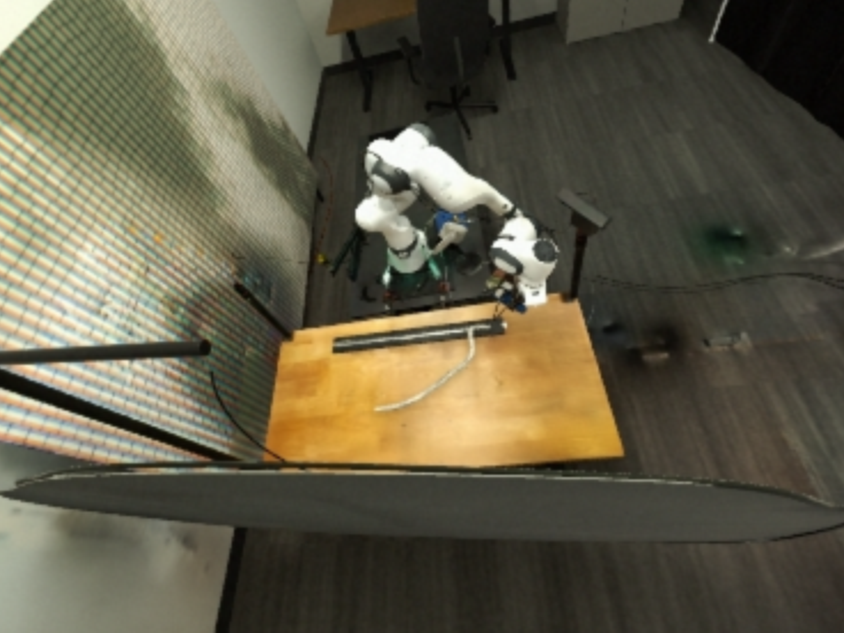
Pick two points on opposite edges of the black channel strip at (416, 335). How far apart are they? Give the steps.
Real size: about 68.5 cm
Endpoints: (333, 346), (506, 325)
Size in the image = sqrt((506 - 333)^2 + (346 - 325)^2) = 174 px
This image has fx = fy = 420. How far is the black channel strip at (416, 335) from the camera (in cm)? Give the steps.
Distance from the camera = focal length * real size / size in the image = 420 * 68.5 / 174 = 165.3 cm
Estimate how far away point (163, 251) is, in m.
1.566
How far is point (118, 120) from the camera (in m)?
1.483
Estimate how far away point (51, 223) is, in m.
1.183
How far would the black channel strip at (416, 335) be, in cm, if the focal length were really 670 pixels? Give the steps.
Distance from the camera = focal length * real size / size in the image = 670 * 68.5 / 174 = 263.8 cm
